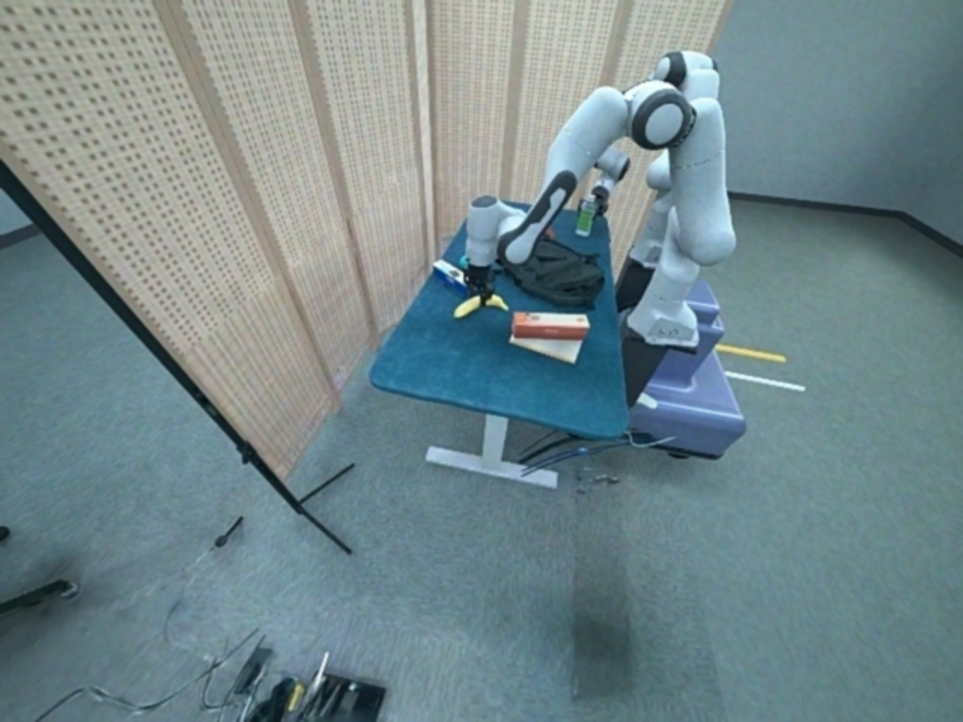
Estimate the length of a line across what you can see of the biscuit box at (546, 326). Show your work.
Physical span ≈ 23.1 cm
Edge pixels: (511, 325), (588, 328)
Span in pixels = sqrt((588 - 511)^2 + (328 - 325)^2) = 77 px
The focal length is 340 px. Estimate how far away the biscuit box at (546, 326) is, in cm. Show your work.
Depth = focal length * physical span / span in pixels = 340 * 23.1 / 77 = 102.0 cm
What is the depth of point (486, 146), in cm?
202.8
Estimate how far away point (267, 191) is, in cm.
105.0
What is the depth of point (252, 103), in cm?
94.6
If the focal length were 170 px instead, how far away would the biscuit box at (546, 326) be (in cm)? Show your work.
Depth = focal length * physical span / span in pixels = 170 * 23.1 / 77 = 51.0 cm
